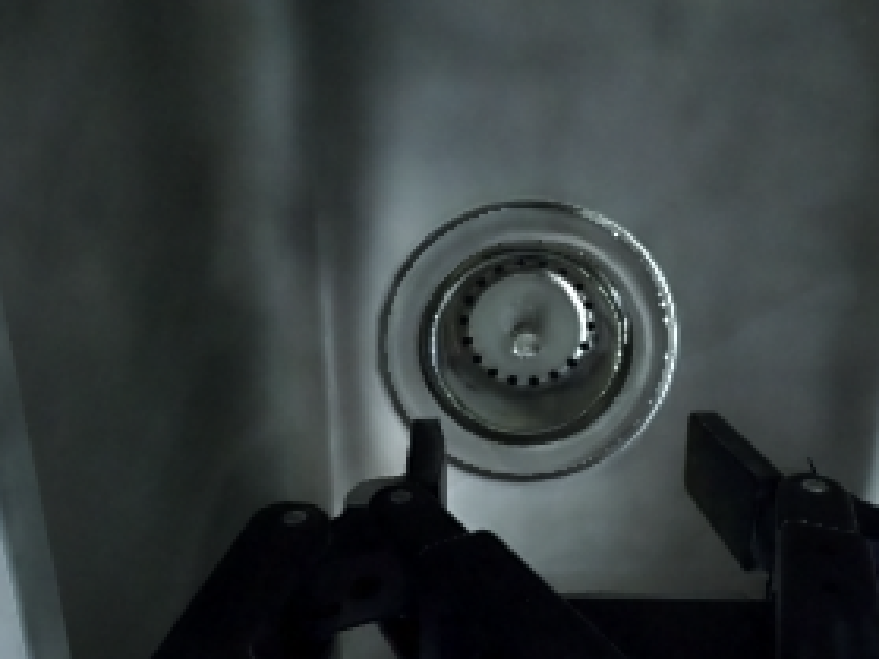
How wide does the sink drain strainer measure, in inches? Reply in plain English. Roughly 3.1 inches.
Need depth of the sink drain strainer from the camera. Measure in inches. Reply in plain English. Somewhere near 11.8 inches.
